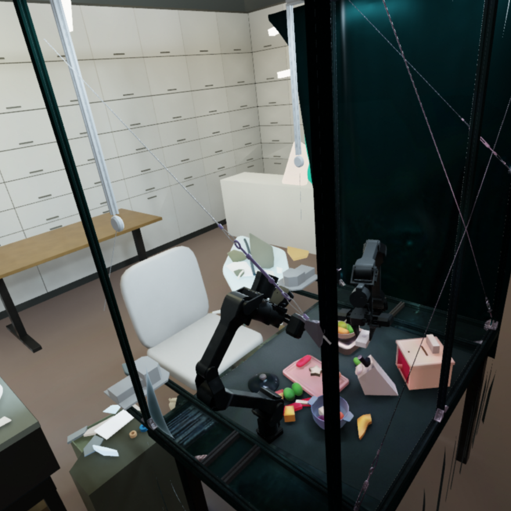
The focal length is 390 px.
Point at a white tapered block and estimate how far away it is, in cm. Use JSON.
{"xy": [375, 378], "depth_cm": 134.3}
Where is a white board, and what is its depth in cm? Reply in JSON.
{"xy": [108, 431], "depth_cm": 164.3}
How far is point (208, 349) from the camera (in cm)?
100.2
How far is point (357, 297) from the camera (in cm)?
126.0
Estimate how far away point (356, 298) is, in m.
1.26
